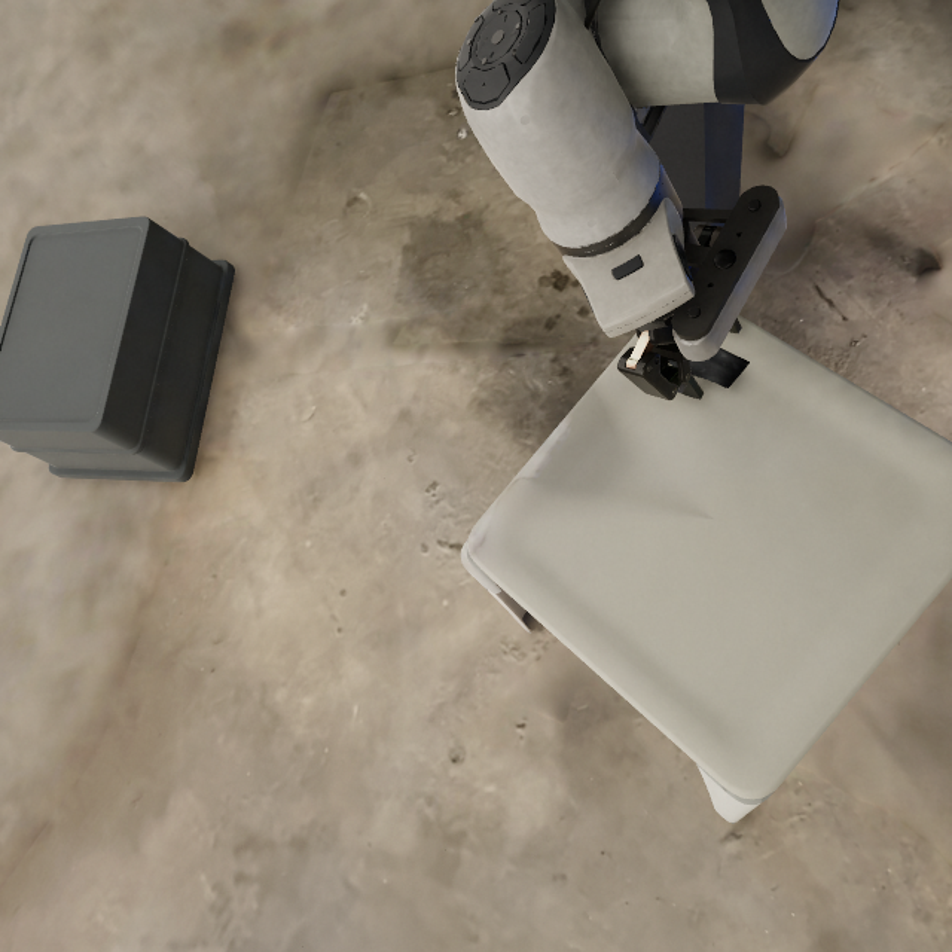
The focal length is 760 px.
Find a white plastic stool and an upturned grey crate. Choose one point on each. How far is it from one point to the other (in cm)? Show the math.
White plastic stool: at (720, 588), depth: about 63.2 cm
Upturned grey crate: at (72, 327), depth: about 123.3 cm
Gap across the image: about 92.6 cm
Depth gap = 123.3 - 63.2 = 60.1 cm
Straight-line distance = sqrt(gap across the image^2 + depth gap^2) = sqrt(92.6^2 + 60.1^2) = 110.4 cm
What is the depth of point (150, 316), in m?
1.246
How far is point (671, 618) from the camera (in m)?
0.637
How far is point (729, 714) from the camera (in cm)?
60.4
